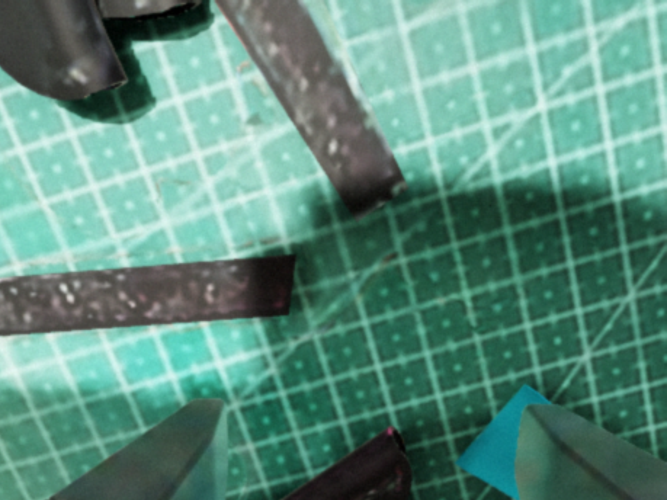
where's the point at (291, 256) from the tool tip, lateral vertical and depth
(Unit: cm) left by 1.2, up by 0.6 and forward by 5.8
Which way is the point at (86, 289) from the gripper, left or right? left
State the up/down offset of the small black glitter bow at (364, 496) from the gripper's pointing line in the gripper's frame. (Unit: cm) down by 4.3
